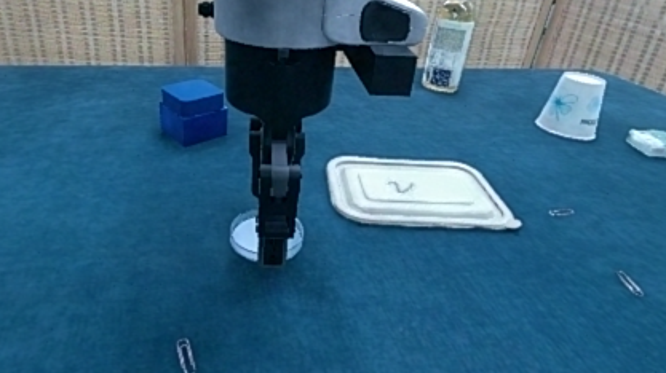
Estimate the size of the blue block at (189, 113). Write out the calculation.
Actual size ≈ 8.5 cm
Edge pixels: (159, 113), (226, 113)
Apparent size = 226 - 159 = 67 px
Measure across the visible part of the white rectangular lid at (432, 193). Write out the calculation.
Actual size ≈ 18.3 cm
Edge pixels: (329, 188), (498, 197)
Apparent size = sqrt((498 - 329)^2 + (197 - 188)^2) = 169 px
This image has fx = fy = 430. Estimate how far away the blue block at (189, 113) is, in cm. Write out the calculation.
Distance = focal length * actual size / apparent size = 430 * 8.5 / 67 = 54.6 cm
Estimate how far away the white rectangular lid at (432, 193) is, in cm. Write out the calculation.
Distance = focal length * actual size / apparent size = 430 * 18.3 / 169 = 46.6 cm
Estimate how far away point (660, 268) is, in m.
0.39
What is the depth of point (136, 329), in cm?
29.8
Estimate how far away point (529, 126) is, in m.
0.66
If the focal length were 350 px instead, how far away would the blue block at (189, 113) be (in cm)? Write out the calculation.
Distance = focal length * actual size / apparent size = 350 * 8.5 / 67 = 44.4 cm
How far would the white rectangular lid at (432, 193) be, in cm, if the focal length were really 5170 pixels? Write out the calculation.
Distance = focal length * actual size / apparent size = 5170 * 18.3 / 169 = 559.8 cm
